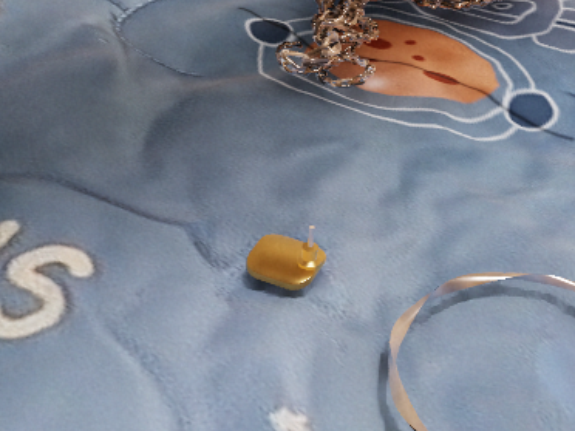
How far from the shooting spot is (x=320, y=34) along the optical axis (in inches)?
10.34

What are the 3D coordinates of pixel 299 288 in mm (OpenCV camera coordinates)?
(2, 13, 193)

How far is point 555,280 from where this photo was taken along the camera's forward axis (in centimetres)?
19.7

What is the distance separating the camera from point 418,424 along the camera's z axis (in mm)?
167

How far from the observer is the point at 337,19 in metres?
0.269

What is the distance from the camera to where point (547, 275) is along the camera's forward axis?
0.197 meters

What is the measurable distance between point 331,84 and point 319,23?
23 mm

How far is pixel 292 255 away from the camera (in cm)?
19.8

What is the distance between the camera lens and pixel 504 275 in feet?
0.646

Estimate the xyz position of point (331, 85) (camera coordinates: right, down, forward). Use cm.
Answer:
(1.0, -3.0, 25.0)

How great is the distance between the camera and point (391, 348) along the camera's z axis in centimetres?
18.0

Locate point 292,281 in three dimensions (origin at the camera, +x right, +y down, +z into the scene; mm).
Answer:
(1, 12, 193)

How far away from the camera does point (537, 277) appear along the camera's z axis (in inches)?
7.76
